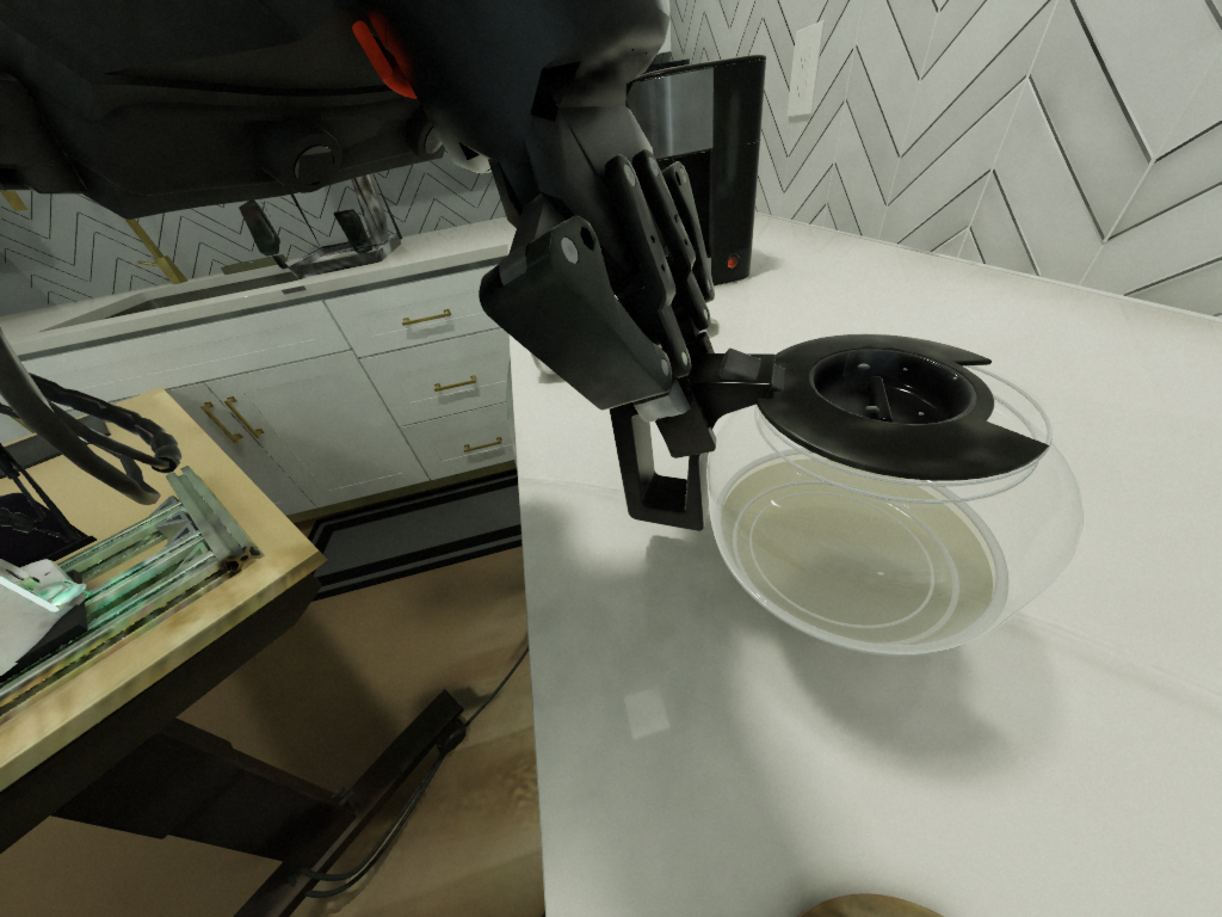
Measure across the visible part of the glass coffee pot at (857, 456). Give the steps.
Actual span ≈ 12.4 cm
Opposite edges: (831, 335), (868, 652)
Apparent span = sqrt((868 - 831)^2 + (652 - 335)^2) = 319 px
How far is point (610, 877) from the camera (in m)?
0.141
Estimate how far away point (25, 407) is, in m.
0.072
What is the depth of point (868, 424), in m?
0.124
